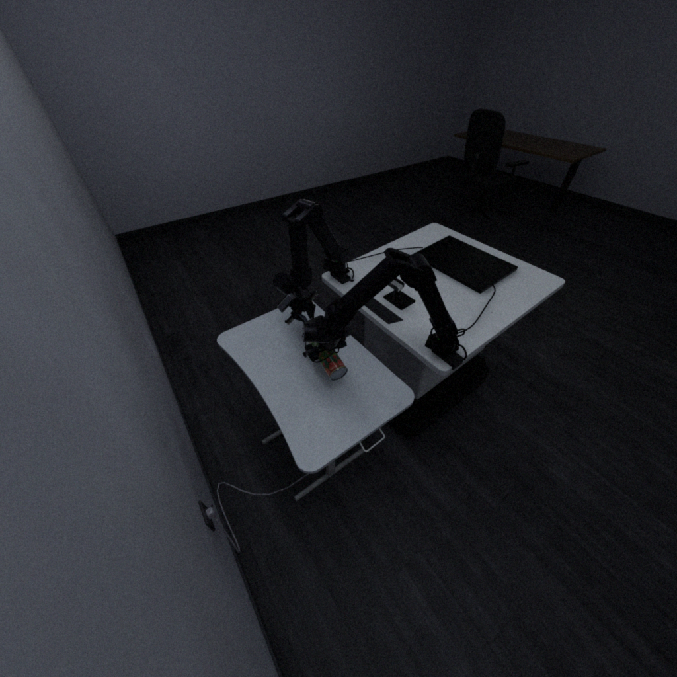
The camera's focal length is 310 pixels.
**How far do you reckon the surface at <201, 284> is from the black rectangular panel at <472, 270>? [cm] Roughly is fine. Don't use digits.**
Two hundred twenty-two centimetres

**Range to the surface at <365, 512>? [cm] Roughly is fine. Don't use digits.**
One hundred thirty-eight centimetres

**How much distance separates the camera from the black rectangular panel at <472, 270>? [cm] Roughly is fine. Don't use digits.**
One hundred thirty-five centimetres

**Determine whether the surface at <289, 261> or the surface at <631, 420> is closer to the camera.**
The surface at <631, 420>

